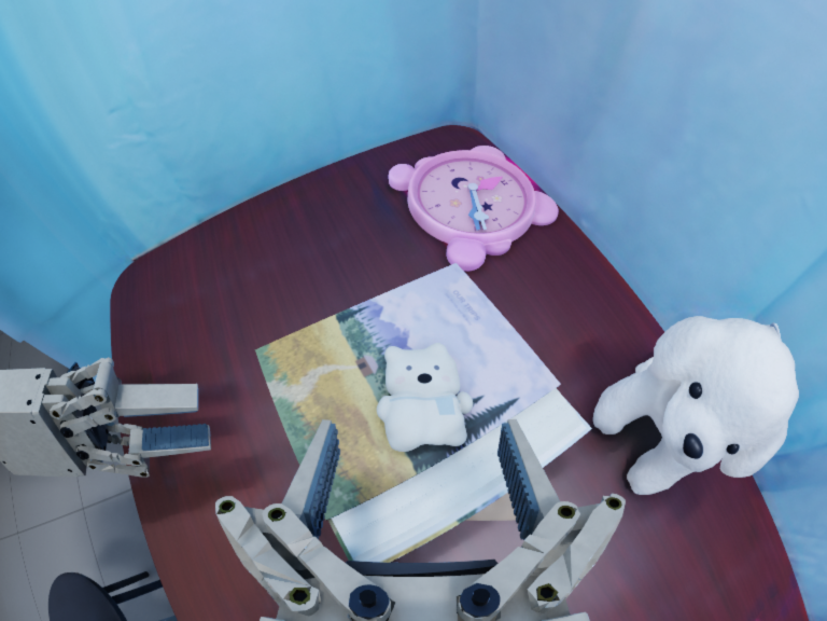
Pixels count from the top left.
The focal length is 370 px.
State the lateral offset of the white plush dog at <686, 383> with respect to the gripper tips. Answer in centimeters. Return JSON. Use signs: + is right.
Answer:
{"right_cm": 18.4}
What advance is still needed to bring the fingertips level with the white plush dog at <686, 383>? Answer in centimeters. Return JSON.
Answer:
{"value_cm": 2.7}
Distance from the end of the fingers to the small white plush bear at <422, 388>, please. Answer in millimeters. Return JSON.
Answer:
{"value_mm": 54}
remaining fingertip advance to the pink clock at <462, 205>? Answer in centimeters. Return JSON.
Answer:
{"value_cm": 32.0}
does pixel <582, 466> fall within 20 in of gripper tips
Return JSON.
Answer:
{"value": true}
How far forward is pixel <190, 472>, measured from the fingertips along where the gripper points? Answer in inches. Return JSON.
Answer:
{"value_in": 3.4}
